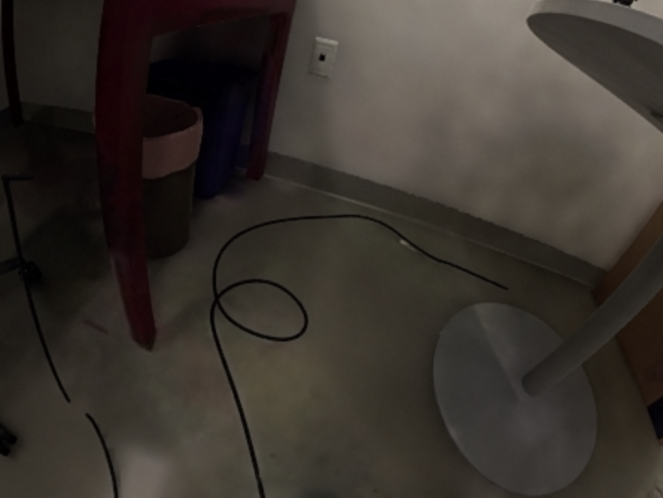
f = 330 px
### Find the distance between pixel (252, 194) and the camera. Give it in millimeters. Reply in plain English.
From where the picture was taken, pixel (252, 194) is about 1087 mm away.

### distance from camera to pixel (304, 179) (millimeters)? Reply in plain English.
Pixel (304, 179) has a depth from the camera of 1172 mm.

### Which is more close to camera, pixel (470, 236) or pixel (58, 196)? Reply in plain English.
Between pixel (470, 236) and pixel (58, 196), the one closer to the camera is pixel (58, 196).

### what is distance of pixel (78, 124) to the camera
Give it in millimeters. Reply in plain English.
In camera coordinates, pixel (78, 124) has a depth of 1155 mm.

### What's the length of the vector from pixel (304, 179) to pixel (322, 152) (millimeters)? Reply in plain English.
The Euclidean distance from pixel (304, 179) to pixel (322, 152) measures 128 mm.

